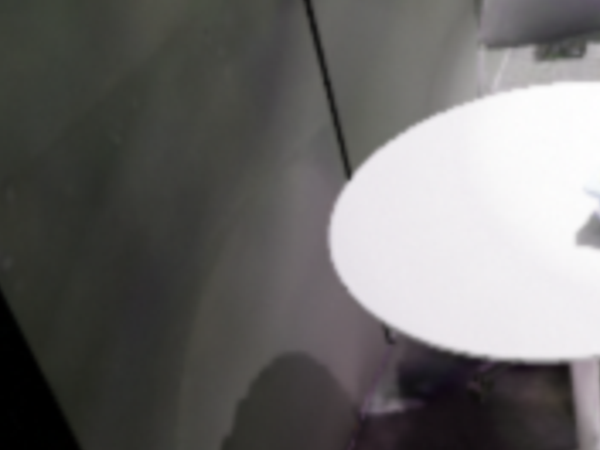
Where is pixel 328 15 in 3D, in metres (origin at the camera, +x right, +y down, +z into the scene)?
(0.081, -0.558, 2.877)

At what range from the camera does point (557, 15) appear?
2724 mm

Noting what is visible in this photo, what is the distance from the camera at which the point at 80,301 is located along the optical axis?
1902mm

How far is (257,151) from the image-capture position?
250.2 cm

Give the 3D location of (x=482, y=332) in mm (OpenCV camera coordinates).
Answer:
(298, 177, 1738)

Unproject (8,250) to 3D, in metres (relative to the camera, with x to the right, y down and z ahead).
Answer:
(-0.432, 0.038, 1.736)

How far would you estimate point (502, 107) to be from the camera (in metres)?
2.330

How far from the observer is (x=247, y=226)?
2.462m

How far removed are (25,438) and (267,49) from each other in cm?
125.1

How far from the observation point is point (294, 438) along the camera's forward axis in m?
2.722

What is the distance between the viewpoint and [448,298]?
1831 mm

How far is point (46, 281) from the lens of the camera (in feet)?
5.967

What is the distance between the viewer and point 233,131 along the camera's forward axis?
2.394m
